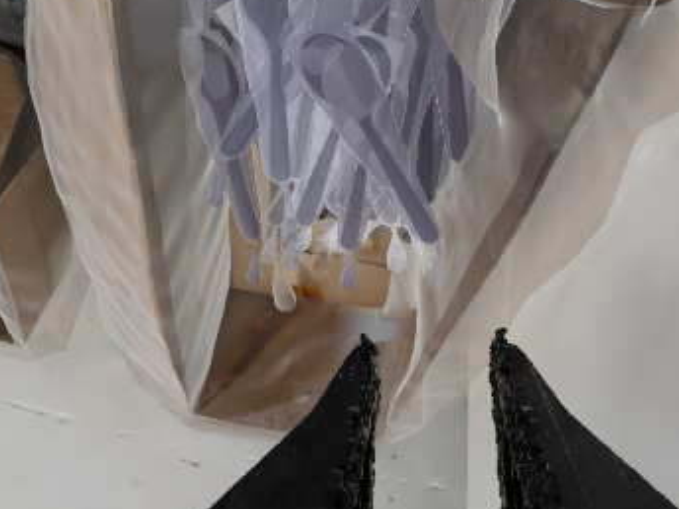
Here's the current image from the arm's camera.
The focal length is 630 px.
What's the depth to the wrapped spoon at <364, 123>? 30.6 cm
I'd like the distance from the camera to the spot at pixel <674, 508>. 7.4 cm
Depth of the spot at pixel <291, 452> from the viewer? 9.6 cm
